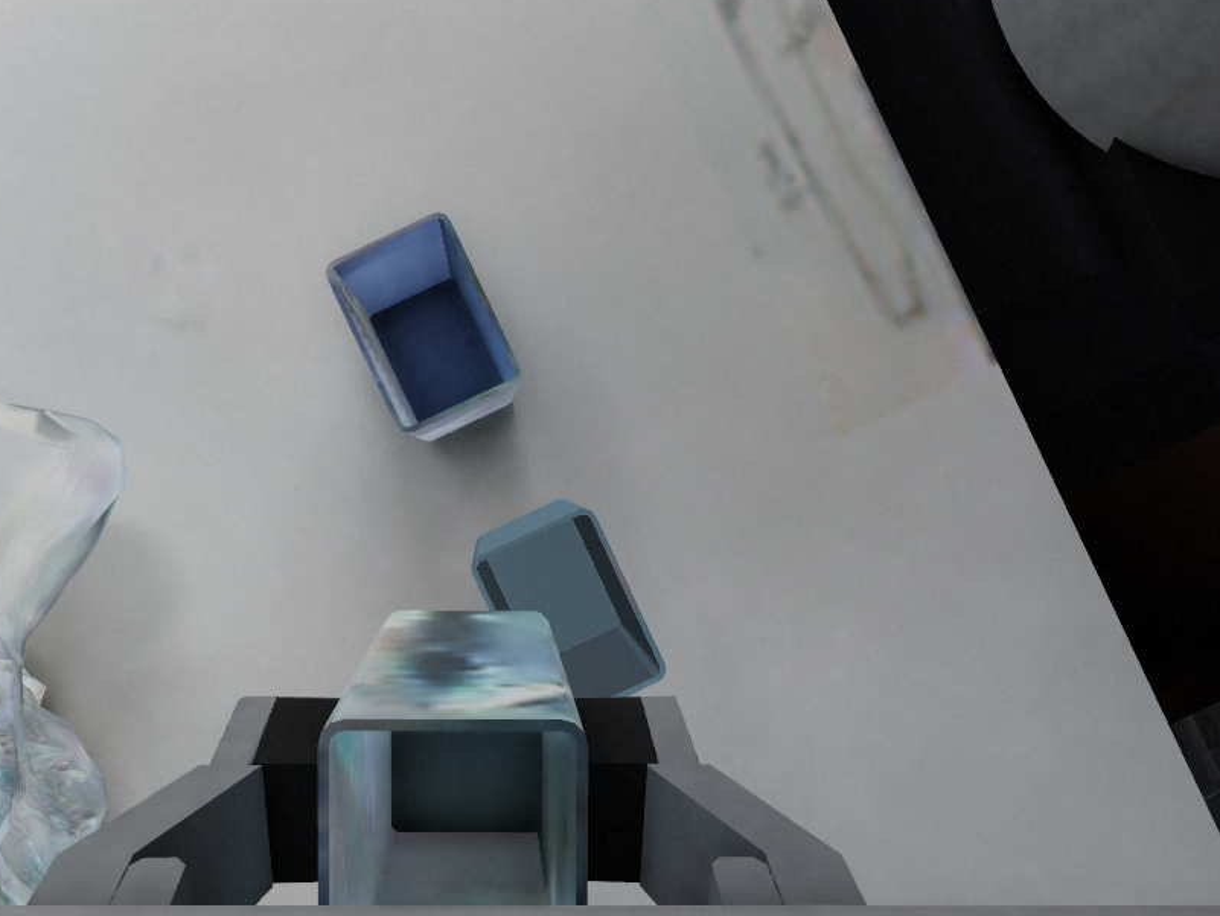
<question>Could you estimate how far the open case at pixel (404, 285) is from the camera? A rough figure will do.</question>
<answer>0.26 metres.</answer>
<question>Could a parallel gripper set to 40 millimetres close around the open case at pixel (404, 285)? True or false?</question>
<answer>True.</answer>
